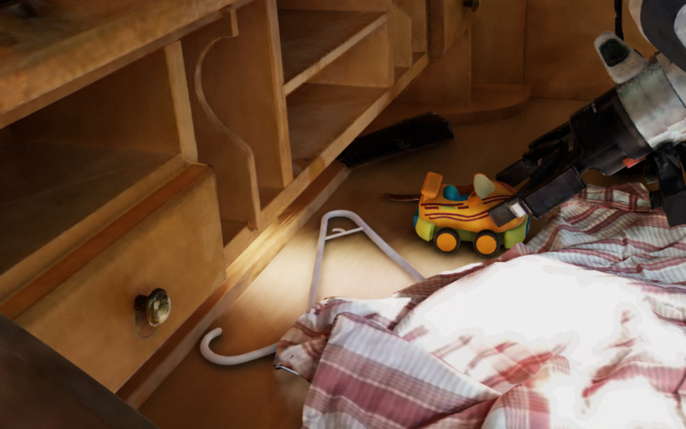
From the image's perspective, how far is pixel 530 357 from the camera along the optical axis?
72.6 centimetres

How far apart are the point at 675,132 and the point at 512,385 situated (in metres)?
0.303

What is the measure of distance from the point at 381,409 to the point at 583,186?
0.307m

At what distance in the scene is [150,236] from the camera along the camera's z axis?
1.612ft

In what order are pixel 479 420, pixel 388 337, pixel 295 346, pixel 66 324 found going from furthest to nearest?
pixel 295 346 > pixel 388 337 > pixel 479 420 > pixel 66 324

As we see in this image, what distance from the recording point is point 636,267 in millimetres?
822

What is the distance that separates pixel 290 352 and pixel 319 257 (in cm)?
18.0

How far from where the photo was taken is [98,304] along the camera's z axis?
0.453m

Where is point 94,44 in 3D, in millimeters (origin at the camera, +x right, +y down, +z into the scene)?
(-105, -72, 363)

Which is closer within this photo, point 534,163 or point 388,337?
point 388,337

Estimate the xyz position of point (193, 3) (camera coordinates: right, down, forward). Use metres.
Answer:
(-0.075, -0.106, 0.433)

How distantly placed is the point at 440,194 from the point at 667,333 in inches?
11.45

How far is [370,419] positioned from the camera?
26.41 inches

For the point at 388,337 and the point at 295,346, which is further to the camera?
the point at 295,346

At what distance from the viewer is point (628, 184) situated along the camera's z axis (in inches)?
39.98

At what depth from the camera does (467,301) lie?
76.4 cm

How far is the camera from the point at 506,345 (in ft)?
2.438
